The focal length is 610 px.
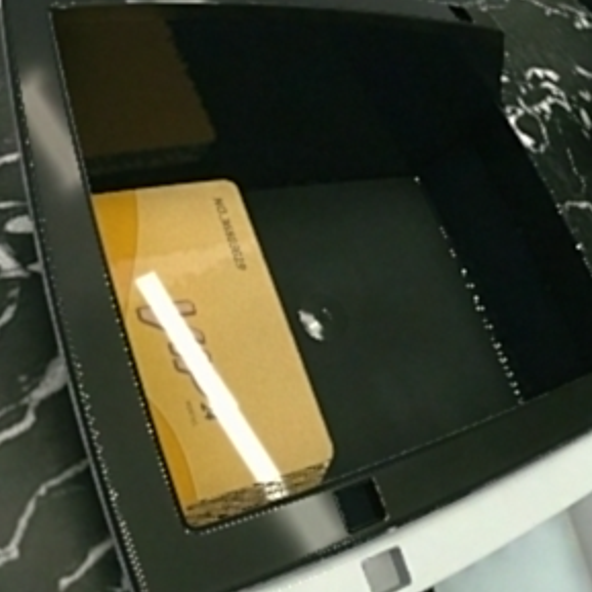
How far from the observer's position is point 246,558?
0.08 meters

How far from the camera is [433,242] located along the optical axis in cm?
22.4

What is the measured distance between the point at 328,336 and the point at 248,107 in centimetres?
7.3

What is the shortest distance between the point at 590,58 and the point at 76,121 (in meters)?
0.37

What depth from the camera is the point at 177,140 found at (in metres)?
0.16

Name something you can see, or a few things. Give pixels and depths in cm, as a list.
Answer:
- black bin [404,343]: 19.9 cm

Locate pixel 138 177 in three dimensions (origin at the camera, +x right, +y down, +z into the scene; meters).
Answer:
(-0.046, -0.035, 0.173)

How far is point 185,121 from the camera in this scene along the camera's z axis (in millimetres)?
158

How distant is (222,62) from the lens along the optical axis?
0.469 feet

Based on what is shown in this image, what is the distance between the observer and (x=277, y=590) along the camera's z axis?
0.07 m

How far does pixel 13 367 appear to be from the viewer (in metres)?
0.15

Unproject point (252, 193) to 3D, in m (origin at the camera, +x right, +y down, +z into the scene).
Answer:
(-0.014, -0.034, 0.203)

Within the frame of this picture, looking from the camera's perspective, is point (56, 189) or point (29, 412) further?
point (29, 412)

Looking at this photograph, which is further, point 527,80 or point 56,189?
point 527,80

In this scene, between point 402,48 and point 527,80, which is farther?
point 527,80

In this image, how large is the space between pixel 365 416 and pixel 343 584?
10.3 centimetres

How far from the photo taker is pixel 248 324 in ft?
0.53
